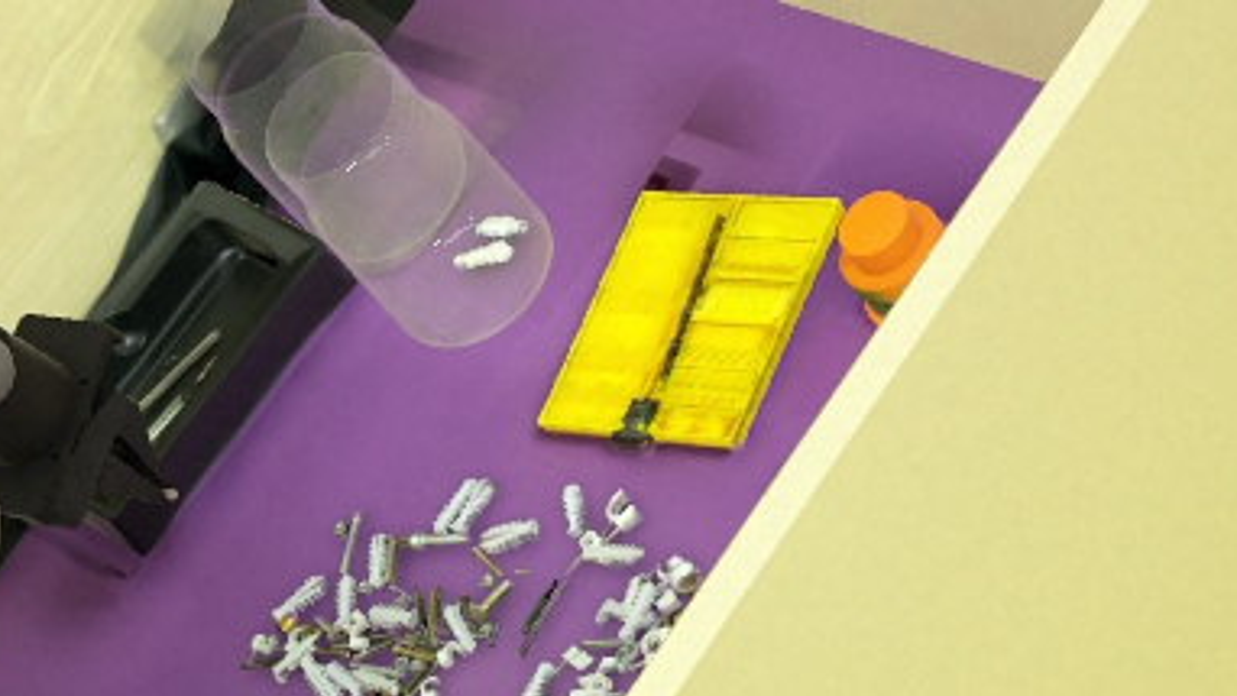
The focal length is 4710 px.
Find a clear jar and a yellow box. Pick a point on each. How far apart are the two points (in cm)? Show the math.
Clear jar: pixel (435, 208), depth ≈ 231.1 cm
Yellow box: pixel (697, 348), depth ≈ 228.4 cm
Difference across the image ≈ 14.5 cm
Depth difference = 231.1 - 228.4 = 2.7 cm
Straight-line distance = √(difference across the image² + depth difference²) = √(14.5² + 2.7²) = 14.7 cm
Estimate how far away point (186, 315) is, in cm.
251.7
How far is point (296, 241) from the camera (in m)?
2.451
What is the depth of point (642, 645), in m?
2.207
